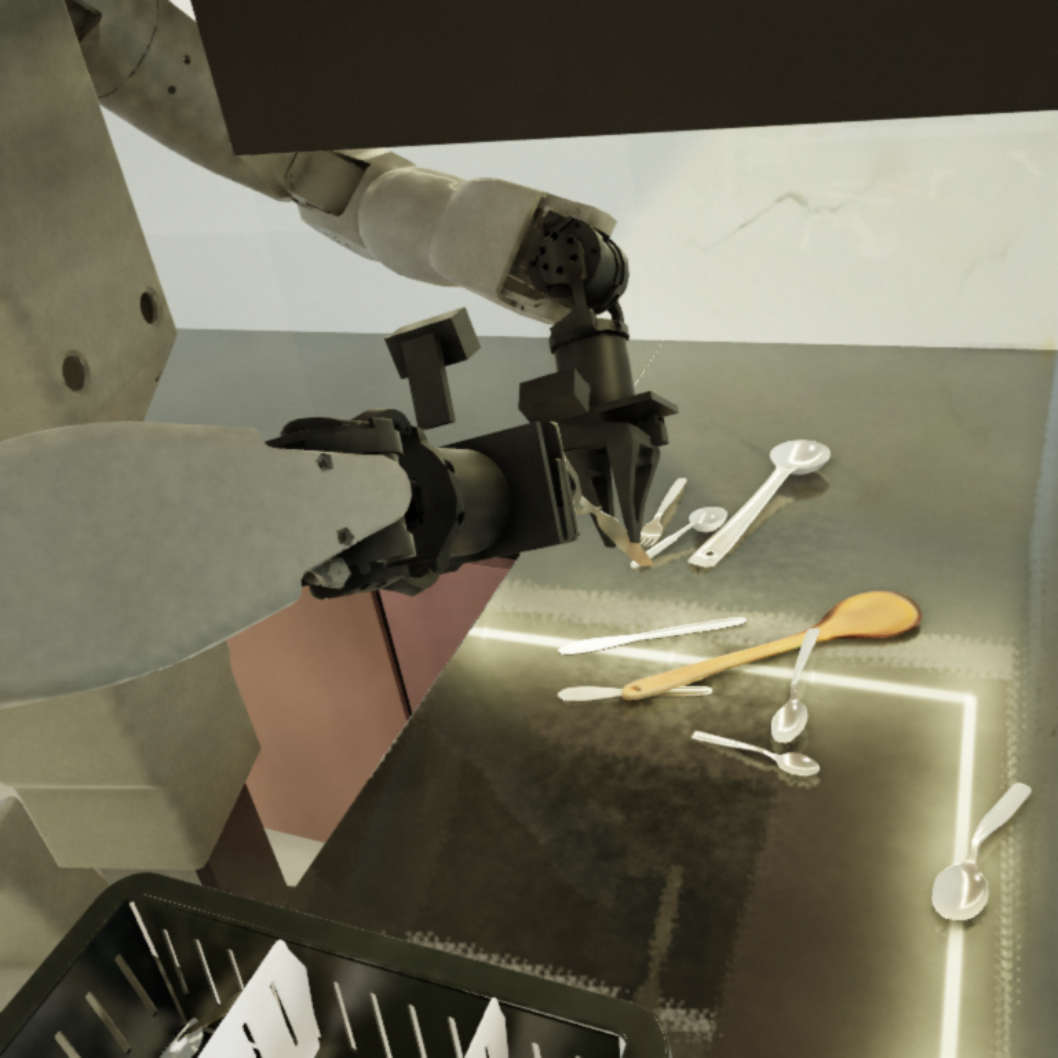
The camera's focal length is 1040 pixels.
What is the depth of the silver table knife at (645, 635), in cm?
104.0
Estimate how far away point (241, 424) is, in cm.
161.3
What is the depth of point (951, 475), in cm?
121.1
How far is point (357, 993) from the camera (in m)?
0.48
